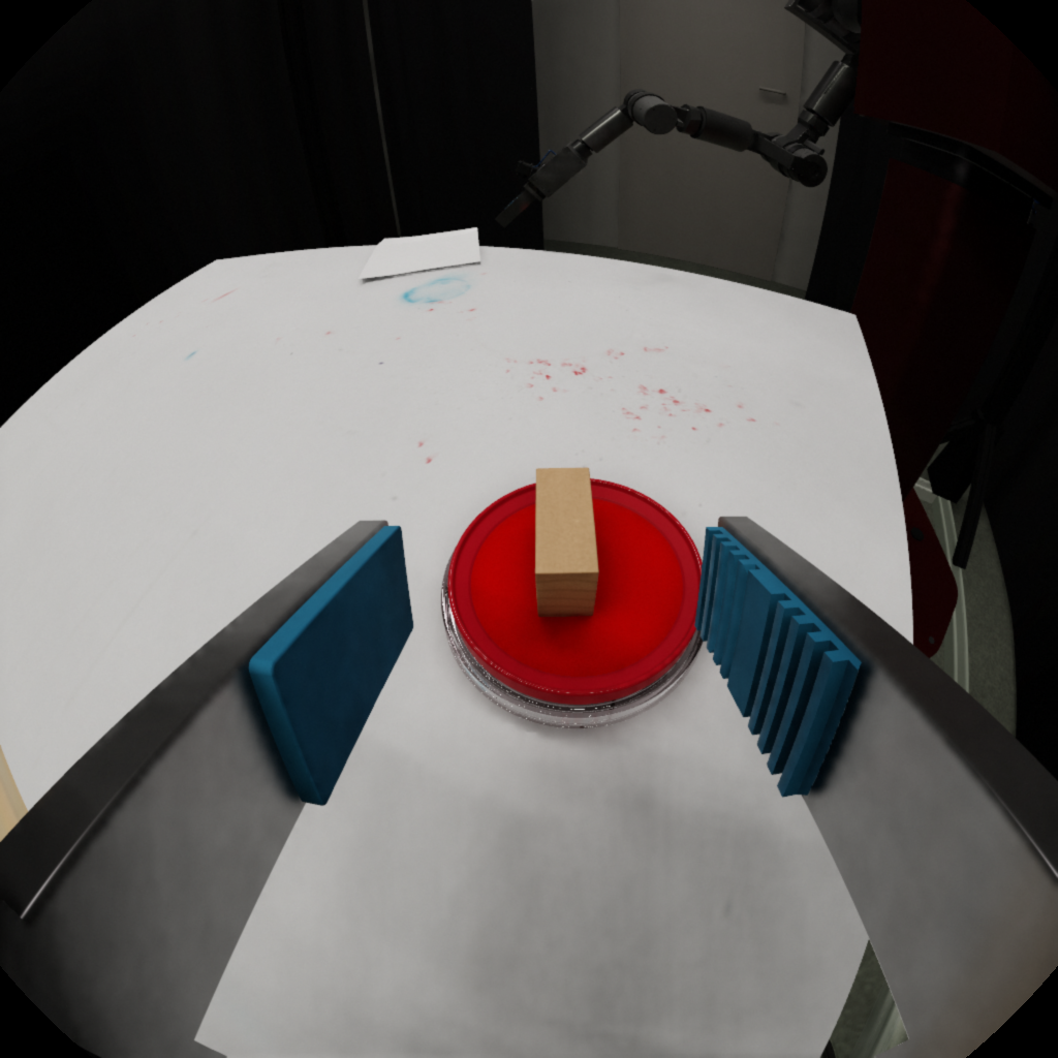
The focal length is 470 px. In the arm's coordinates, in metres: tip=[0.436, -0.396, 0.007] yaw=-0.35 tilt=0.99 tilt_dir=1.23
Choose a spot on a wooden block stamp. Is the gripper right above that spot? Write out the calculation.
Wooden block stamp: pixel (569, 567)
Spot straight below the gripper: (554, 665)
Error right in the image: about 0.003 m
Error up in the image: about 0.014 m
Image right, in the arm's axes = (cos(yaw), sin(yaw)) = (cos(-0.35), sin(-0.35)) = (0.939, -0.343)
Image up, in the arm's axes = (-sin(yaw), cos(yaw)) = (0.343, 0.939)
Move = error right * image right + error up * image up = 0.003 * (0.939, -0.343) + 0.014 * (0.343, 0.939) = (0.008, 0.012) m
Target = tip + move = (0.436, -0.396) + (0.008, 0.012) = (0.444, -0.384) m
Distance to move = sqrt(0.008^2 + 0.012^2) = 0.014 m
Lined up (within 0.02 m)? 0.014 < 0.02, so yes
